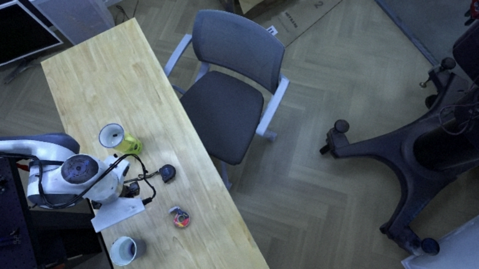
From the camera, how far is the office chair at (x=215, y=120)?
1459 millimeters.
Say which is nearer to the lens: the tape dispenser at (x=186, y=220) or the screen at (x=20, y=30).
The tape dispenser.
Can you estimate how wide the gray paper cup at (x=126, y=247) actually is?
89 millimeters.
